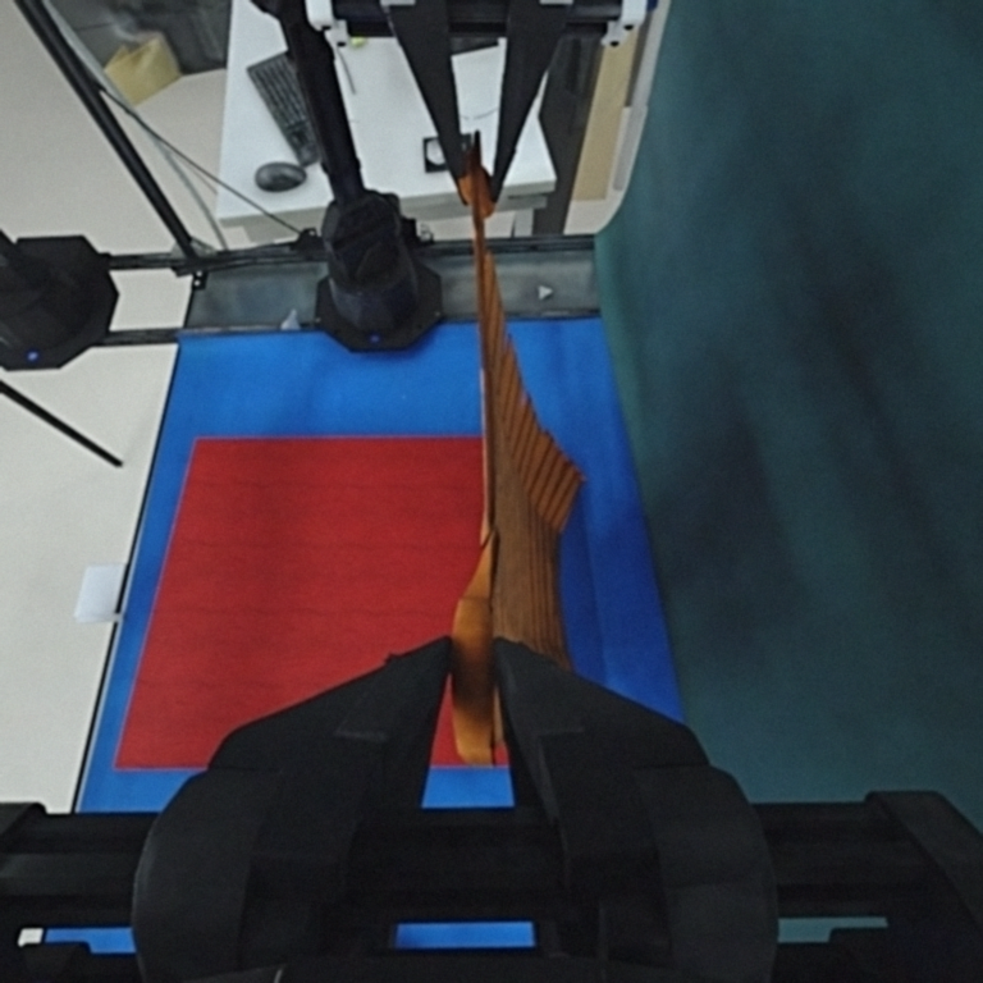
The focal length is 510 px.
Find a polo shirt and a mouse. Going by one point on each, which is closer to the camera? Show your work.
Polo shirt: at (525, 597), depth ≈ 46.0 cm
Mouse: at (293, 175), depth ≈ 98.8 cm
Depths: 46.0 < 98.8
Answer: polo shirt
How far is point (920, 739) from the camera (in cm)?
30.4
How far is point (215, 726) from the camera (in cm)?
54.5
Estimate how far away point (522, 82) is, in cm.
23.9
